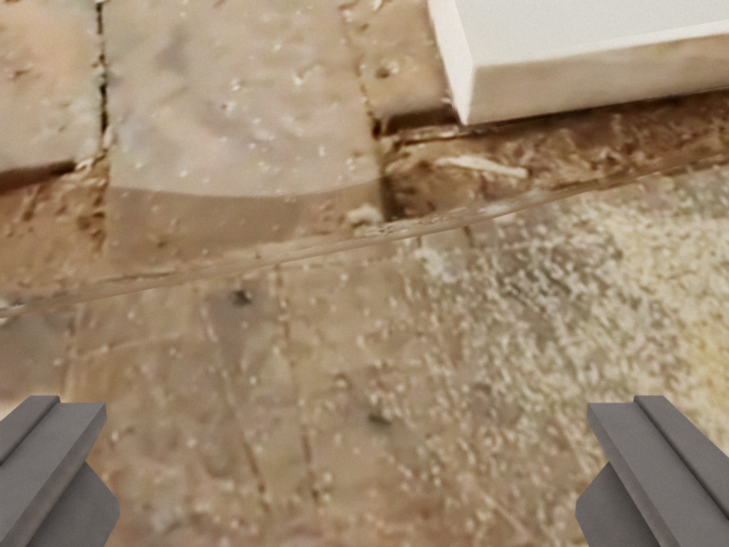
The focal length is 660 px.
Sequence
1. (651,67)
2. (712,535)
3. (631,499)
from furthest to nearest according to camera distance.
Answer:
(651,67) → (631,499) → (712,535)

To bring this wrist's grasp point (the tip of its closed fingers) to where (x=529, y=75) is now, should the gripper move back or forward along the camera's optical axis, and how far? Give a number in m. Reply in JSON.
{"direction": "forward", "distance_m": 0.203}

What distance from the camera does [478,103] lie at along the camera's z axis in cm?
33.3

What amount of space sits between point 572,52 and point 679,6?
0.059 metres

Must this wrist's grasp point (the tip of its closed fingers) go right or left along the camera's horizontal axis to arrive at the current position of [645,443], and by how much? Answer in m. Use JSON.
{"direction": "right", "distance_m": 0.042}

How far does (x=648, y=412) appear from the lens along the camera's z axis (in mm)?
99

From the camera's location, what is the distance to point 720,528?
0.076 metres

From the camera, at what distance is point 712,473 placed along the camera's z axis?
0.084 meters

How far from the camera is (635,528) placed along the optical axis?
0.308 ft

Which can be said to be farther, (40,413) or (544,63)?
(544,63)

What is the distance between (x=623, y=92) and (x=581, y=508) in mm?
296

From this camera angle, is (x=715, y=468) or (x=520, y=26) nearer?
(x=715, y=468)

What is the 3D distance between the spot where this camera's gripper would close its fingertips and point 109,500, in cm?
4.1

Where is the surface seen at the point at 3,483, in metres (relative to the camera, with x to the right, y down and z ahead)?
(-0.046, 0.027, 0.084)

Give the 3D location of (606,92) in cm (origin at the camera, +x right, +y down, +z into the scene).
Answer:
(12.7, -9.5, 34.8)

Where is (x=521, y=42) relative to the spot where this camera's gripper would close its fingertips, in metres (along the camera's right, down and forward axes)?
(0.076, -0.135, 0.192)

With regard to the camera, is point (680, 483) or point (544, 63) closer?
point (680, 483)

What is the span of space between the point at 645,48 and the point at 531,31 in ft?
0.192

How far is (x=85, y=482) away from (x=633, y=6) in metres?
0.321

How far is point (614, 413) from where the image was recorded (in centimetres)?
10.0

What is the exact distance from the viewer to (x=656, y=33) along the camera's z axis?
1.031 feet

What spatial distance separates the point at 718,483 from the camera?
0.270 ft

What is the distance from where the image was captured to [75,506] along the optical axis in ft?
0.328

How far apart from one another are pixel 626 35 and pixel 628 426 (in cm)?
26.8

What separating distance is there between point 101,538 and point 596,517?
0.077 metres

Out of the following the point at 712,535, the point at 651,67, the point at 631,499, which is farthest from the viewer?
the point at 651,67

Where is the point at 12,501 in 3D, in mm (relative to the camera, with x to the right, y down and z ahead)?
(-43, 28, 81)
